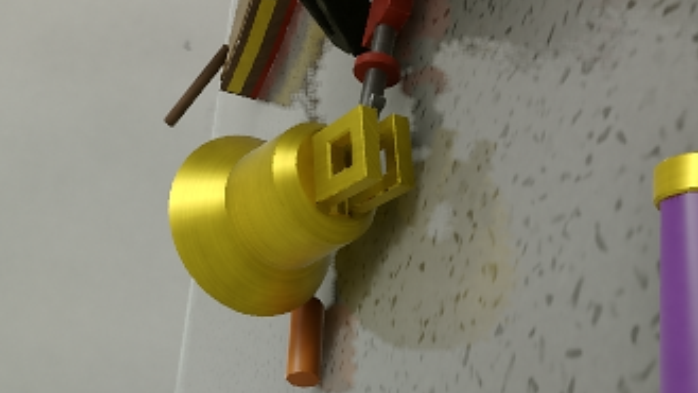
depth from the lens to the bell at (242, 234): 21.1 cm
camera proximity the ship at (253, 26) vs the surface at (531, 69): the surface at (531, 69)
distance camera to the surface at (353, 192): 19.1 cm
